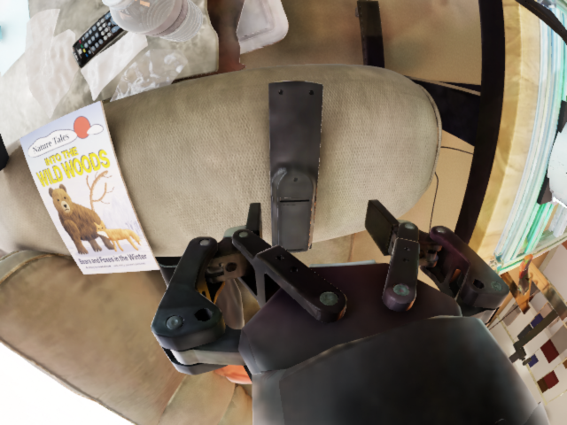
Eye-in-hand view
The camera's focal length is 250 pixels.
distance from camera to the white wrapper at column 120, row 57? 0.264 meters
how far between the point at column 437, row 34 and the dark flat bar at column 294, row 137 1.067 meters
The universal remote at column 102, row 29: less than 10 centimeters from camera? no
